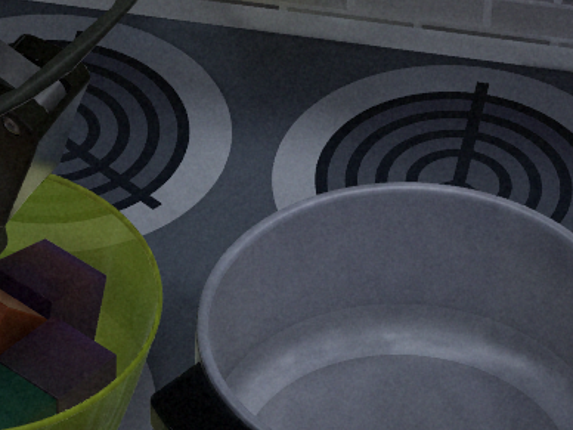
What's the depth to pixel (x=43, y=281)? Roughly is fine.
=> ~4 ft
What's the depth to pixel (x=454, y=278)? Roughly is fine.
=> ~4 ft
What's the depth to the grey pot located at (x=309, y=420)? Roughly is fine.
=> ~4 ft
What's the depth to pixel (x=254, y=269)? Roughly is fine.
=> ~4 ft
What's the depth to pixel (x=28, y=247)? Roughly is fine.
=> ~4 ft
